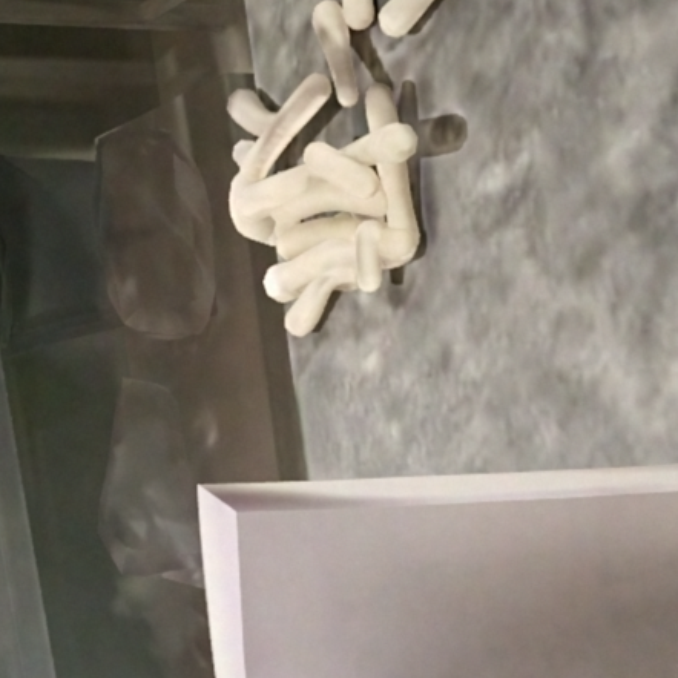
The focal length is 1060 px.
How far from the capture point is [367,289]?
45.3 cm

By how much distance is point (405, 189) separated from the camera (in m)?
0.442

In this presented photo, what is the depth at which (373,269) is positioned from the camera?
17.71 inches

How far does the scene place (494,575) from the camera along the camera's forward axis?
87 millimetres

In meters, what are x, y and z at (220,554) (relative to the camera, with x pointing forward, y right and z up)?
(0.085, -0.010, -0.018)

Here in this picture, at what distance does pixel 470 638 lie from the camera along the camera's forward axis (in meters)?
0.087

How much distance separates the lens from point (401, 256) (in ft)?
1.455

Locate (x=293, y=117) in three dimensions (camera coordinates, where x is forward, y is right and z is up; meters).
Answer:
(0.474, -0.020, 0.095)

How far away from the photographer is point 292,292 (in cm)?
50.4

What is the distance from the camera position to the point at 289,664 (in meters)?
0.082

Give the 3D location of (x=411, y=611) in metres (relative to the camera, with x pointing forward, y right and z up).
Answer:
(0.085, 0.006, -0.022)

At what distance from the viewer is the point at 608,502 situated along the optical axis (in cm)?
9.1

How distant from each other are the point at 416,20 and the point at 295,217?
0.338ft
